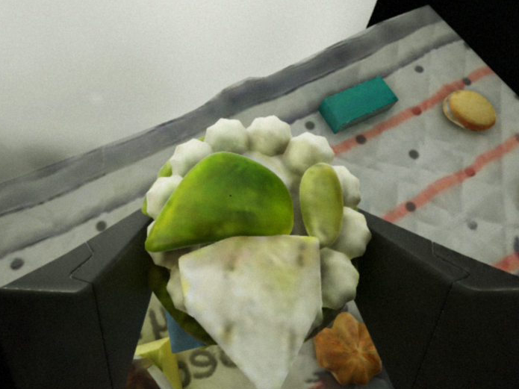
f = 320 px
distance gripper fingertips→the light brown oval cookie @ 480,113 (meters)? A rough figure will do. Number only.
0.29
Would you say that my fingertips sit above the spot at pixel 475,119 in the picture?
no
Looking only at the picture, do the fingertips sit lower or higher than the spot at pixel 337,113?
lower
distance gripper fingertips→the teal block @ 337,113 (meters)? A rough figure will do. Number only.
0.20
